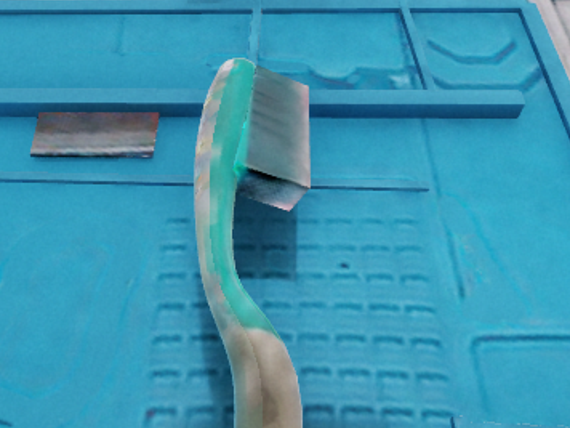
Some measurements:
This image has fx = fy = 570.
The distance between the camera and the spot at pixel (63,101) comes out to 154 mm.
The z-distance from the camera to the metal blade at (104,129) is 154 mm.
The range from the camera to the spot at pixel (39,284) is 127 mm.
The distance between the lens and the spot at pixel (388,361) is 122 mm.
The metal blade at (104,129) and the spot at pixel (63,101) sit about 14 mm from each other.
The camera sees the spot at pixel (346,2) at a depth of 193 mm.
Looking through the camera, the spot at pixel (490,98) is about 164 mm away.
